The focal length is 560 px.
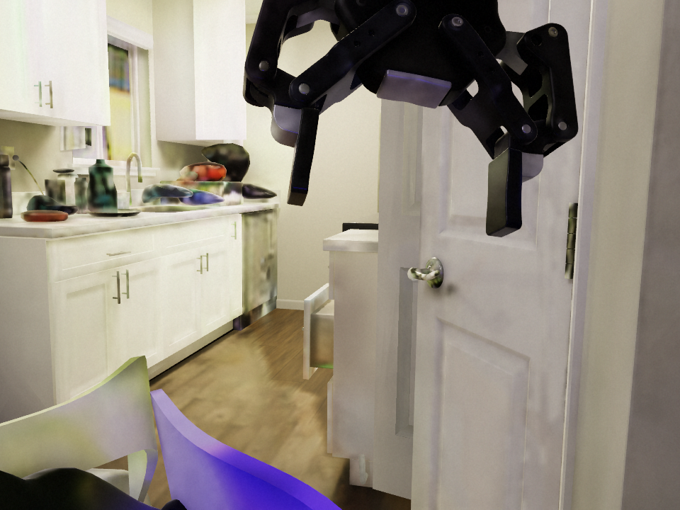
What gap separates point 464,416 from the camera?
1.080 meters

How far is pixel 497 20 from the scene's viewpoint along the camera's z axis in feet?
0.856

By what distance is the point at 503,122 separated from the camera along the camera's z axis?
249mm

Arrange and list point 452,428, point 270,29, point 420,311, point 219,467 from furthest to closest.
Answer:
point 420,311
point 452,428
point 270,29
point 219,467

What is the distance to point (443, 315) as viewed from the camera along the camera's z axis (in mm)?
1141

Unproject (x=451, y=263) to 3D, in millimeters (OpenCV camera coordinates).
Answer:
(222, 16, 1103)

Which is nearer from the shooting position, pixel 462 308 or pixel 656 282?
pixel 656 282

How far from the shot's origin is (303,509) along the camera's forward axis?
3.79 inches

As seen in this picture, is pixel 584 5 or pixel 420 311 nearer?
pixel 584 5

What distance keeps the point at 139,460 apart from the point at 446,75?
19.6cm

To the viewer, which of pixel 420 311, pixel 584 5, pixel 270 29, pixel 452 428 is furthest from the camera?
pixel 420 311

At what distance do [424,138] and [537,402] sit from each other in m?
0.591

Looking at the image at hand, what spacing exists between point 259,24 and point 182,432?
7.01 inches

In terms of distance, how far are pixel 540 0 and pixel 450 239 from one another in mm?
450

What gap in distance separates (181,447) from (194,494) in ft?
0.057

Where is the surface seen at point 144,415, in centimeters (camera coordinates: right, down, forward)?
(-5.2, 4.3, 15.0)

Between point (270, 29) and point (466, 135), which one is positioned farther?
point (466, 135)

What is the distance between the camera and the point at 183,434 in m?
0.115

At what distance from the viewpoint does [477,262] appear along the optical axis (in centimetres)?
102.0

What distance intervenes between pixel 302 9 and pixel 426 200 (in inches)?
37.98

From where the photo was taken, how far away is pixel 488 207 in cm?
25.9

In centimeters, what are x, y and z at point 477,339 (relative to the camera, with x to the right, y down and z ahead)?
(25.8, 15.9, 104.2)

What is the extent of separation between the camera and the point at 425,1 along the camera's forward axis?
0.838 feet
